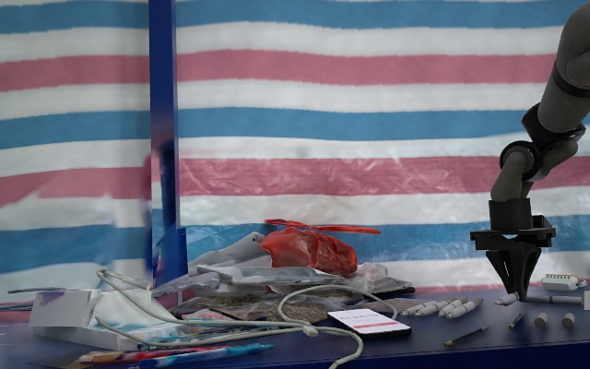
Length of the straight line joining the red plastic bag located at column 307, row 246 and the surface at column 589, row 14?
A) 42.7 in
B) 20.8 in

B

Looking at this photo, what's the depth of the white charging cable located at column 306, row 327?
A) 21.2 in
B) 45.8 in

A

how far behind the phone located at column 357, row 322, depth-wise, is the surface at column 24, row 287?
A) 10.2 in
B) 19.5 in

A

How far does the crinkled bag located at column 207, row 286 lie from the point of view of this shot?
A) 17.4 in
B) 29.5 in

B

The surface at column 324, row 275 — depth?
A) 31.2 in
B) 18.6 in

A

